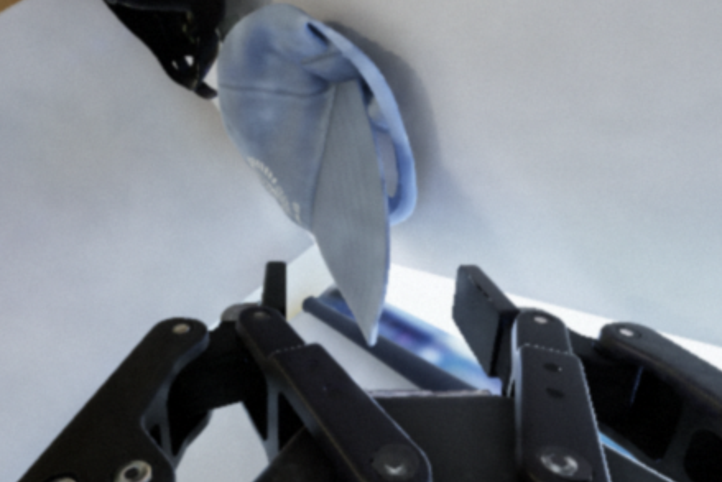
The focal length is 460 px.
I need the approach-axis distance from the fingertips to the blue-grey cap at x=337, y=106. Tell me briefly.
Around 4.2 inches forward.
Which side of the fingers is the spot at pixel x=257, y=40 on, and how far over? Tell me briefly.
1.8 inches to the left, more or less.
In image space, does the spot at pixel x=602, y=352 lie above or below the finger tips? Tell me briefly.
In the shot, the spot at pixel x=602, y=352 is below the finger tips.
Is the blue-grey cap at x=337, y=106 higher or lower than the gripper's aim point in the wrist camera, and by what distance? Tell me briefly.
Around 2.2 inches up, I think.
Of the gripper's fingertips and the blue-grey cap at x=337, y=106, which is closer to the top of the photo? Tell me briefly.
The blue-grey cap at x=337, y=106 is closer to the top edge than the gripper's fingertips.
